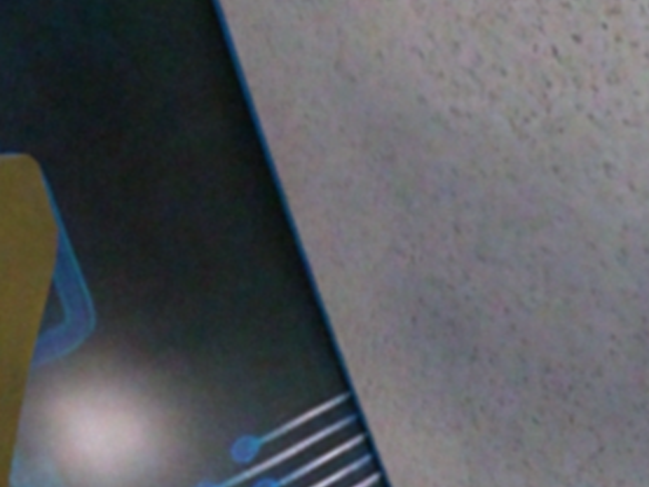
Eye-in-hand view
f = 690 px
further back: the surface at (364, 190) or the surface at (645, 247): the surface at (364, 190)
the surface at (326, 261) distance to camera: 0.44 m
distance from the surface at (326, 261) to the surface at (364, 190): 0.08 m
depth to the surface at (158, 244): 0.44 m
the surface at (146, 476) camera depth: 0.44 m
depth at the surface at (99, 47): 0.42 m
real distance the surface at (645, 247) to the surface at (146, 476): 0.35 m
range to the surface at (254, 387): 0.47 m
